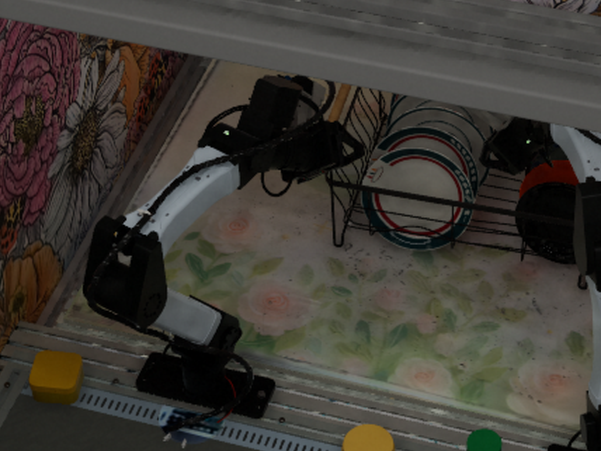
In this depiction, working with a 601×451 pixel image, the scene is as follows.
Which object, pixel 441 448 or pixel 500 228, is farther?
pixel 500 228

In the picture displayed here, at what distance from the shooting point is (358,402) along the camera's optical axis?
2524 mm

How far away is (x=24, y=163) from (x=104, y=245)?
1.298 ft

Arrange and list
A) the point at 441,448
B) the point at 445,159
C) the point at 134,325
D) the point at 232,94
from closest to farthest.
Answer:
the point at 134,325
the point at 441,448
the point at 445,159
the point at 232,94

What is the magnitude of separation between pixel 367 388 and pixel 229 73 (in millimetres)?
751

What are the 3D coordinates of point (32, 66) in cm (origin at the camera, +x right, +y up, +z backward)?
(-38.6, 22.9, -250.4)

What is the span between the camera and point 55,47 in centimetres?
256.6

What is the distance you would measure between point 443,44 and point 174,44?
0.27 meters

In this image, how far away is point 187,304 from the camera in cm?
235.7

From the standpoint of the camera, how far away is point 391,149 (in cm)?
272.3

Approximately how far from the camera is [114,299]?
2219mm

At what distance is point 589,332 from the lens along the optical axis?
8.525ft

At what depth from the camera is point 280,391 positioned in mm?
2544

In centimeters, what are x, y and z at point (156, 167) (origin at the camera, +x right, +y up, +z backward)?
(-24.0, 9.6, -288.4)

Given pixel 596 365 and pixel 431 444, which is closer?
pixel 596 365

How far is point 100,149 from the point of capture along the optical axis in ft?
9.29

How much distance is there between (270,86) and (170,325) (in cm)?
35.1

